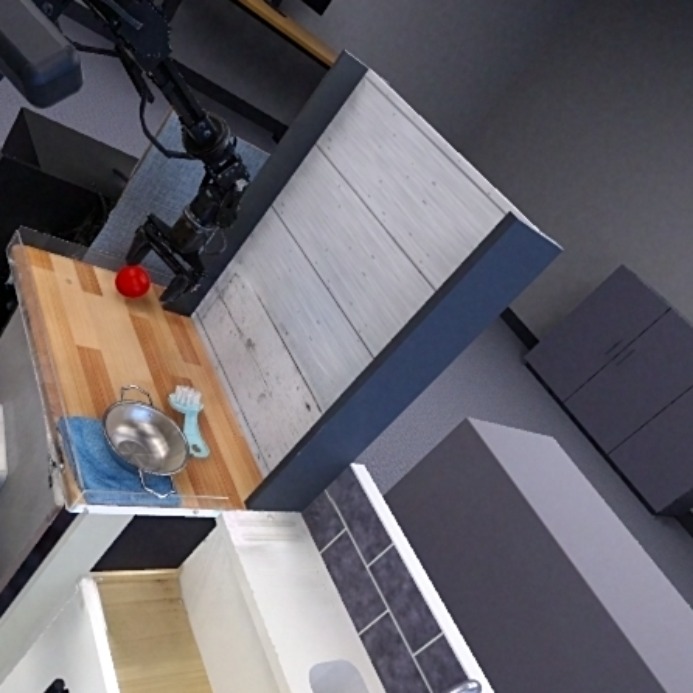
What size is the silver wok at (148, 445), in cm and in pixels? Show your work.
Real size ≈ 9.4 cm
Edge pixels: (112, 405), (173, 473)
Size in pixels = √((173 − 112)² + (473 − 405)²) = 91 px
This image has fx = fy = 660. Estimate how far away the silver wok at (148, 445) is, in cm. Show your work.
Depth = focal length × real size / size in pixels = 660 × 9.4 / 91 = 68.2 cm
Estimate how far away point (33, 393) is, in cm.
71.9
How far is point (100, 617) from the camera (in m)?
0.66
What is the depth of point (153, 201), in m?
0.89
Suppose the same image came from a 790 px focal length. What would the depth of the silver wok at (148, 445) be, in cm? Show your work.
Depth = focal length × real size / size in pixels = 790 × 9.4 / 91 = 81.6 cm
